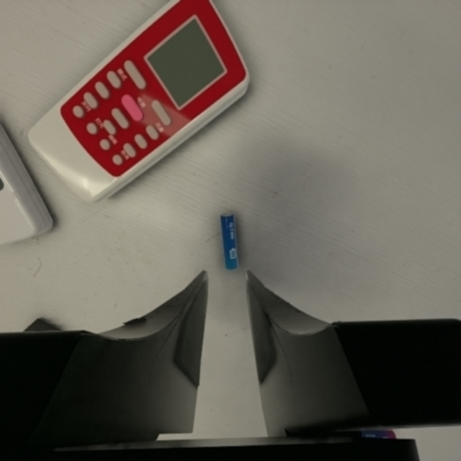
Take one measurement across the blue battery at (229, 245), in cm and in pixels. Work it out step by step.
True size ~ 4.5 cm
Opposite edges: (226, 212), (232, 270)
Size in pixels = sqrt((232 - 226)**2 + (270 - 212)**2) = 58 px
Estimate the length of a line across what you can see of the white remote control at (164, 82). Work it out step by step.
True size ~ 12.4 cm
Opposite edges: (56, 173), (228, 30)
Size in pixels = sqrt((228 - 56)**2 + (173 - 30)**2) = 224 px
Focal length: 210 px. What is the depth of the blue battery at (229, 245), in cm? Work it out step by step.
Depth = focal length * true size / size in pixels = 210 * 4.5 / 58 = 16.3 cm
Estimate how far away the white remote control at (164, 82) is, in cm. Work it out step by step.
Depth = focal length * true size / size in pixels = 210 * 12.4 / 224 = 11.6 cm
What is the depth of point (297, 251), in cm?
16.9
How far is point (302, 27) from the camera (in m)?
0.120
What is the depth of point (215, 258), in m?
0.169
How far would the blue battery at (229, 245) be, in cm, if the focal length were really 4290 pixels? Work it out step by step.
Depth = focal length * true size / size in pixels = 4290 * 4.5 / 58 = 332.8 cm
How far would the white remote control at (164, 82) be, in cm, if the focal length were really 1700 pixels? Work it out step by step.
Depth = focal length * true size / size in pixels = 1700 * 12.4 / 224 = 94.1 cm
